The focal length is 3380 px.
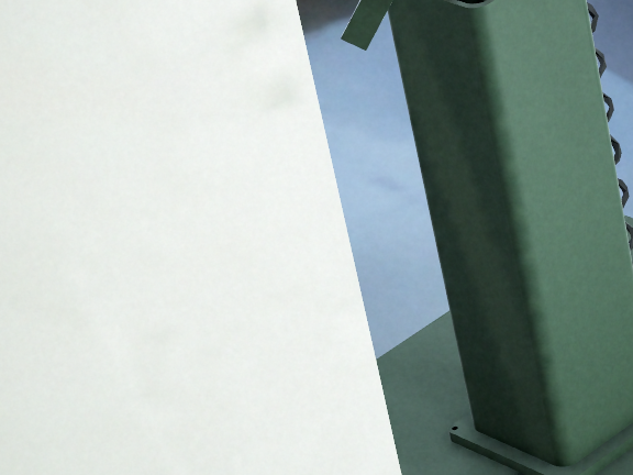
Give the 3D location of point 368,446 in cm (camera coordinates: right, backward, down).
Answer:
(3.8, -245.6, 15.2)

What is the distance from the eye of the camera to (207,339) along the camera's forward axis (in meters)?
2.346

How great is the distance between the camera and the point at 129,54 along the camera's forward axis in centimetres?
223.1

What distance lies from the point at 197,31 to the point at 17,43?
134mm

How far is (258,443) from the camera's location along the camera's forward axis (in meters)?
2.402

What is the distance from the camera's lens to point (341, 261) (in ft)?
7.818

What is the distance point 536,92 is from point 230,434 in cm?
94.7

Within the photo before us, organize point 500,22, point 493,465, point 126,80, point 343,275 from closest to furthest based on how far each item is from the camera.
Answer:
point 126,80 → point 343,275 → point 500,22 → point 493,465

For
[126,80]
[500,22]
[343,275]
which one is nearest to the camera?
[126,80]

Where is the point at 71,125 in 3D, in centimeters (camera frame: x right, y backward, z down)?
(-16.1, -222.7, -7.3)

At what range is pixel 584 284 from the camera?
132.66 inches

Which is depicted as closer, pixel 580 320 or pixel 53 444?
pixel 53 444

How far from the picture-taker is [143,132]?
225.8 centimetres

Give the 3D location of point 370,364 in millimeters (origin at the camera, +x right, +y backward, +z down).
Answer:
(39, -2430, 91)

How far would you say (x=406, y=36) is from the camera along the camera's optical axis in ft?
10.739

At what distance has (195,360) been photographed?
234.6cm

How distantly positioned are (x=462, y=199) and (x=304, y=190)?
39.43 inches

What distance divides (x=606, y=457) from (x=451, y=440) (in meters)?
0.182

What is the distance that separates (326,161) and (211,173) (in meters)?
0.092

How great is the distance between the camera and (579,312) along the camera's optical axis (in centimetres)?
337.7

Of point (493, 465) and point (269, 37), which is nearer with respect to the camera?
point (269, 37)

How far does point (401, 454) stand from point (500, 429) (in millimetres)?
115

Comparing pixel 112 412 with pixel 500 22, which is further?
pixel 500 22
